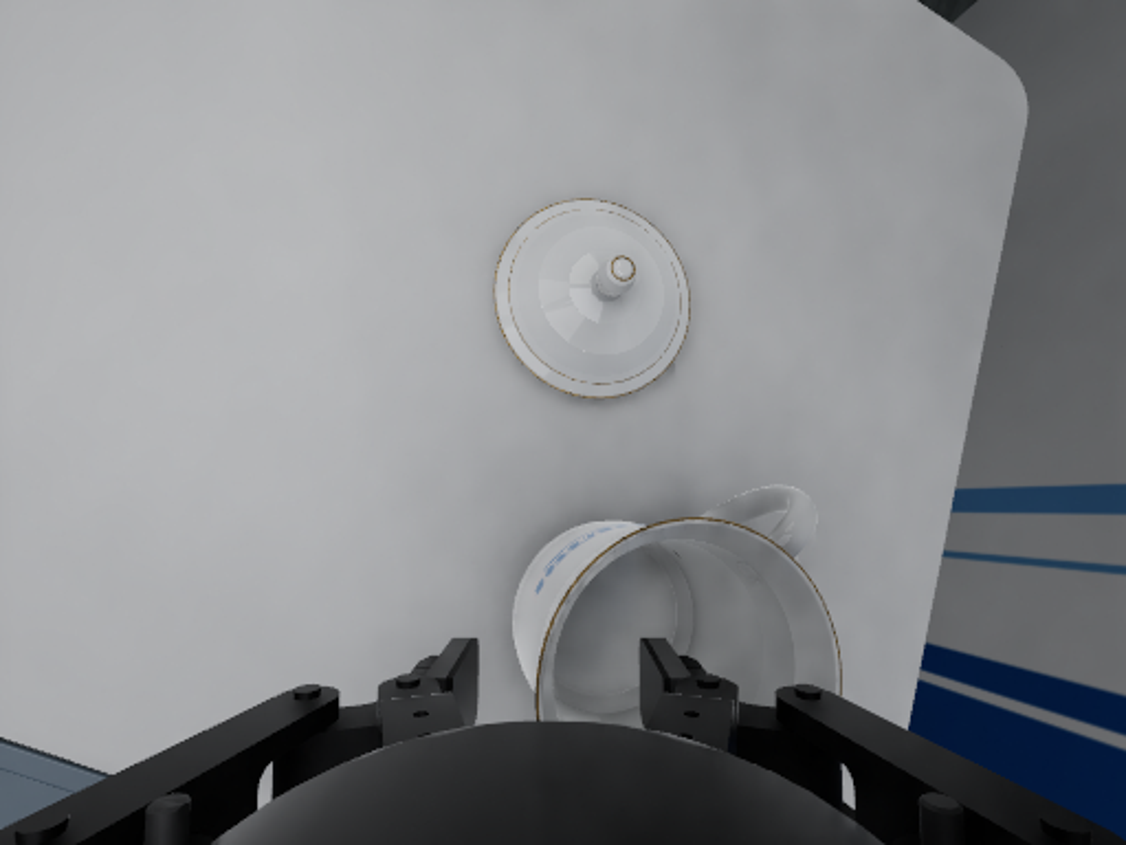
- I'd like to know the width of the white lid. Use inches. No need to be exact. Digits only.
= 4
- The white lid is how far from the camera in inches? No need to be exact. Digits only.
= 10
